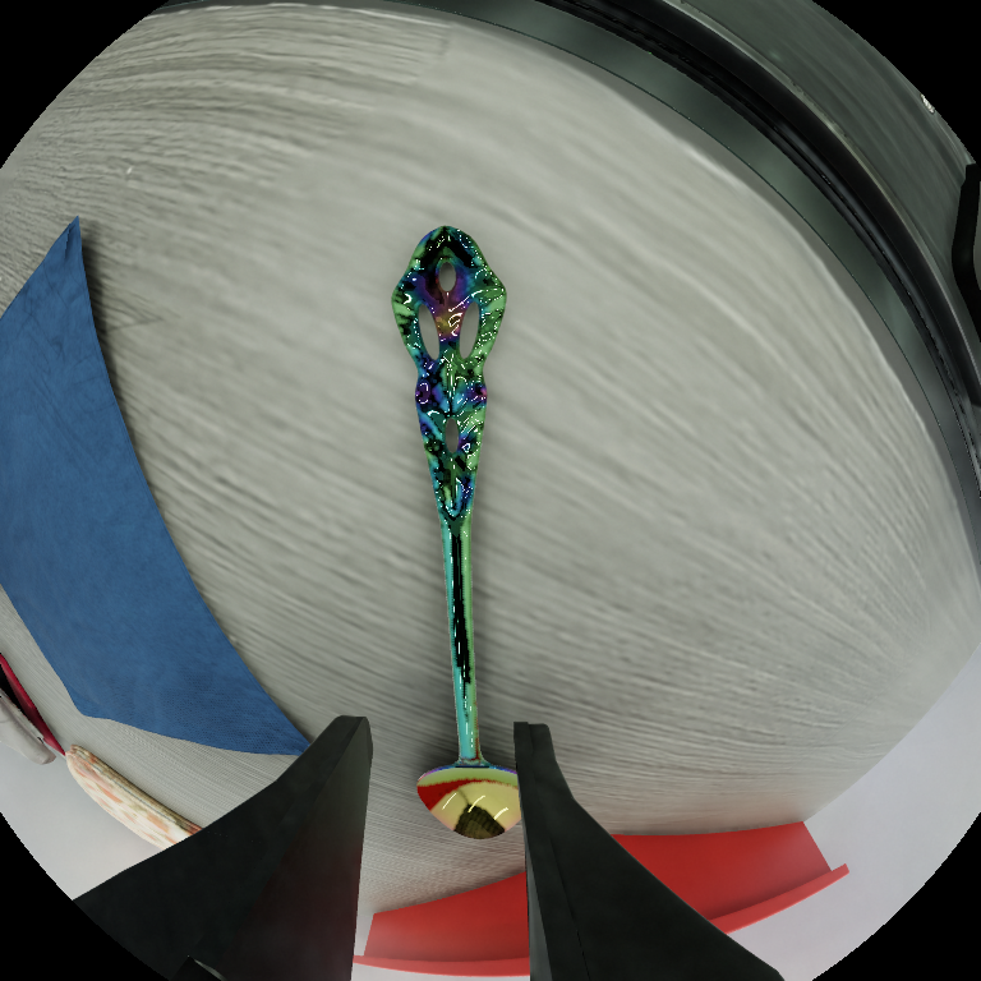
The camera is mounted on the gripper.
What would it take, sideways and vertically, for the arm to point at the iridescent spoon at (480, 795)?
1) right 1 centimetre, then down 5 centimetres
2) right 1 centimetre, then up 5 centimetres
1

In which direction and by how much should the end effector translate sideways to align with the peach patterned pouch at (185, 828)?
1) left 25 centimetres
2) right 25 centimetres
1

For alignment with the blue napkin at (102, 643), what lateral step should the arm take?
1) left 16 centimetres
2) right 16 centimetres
1

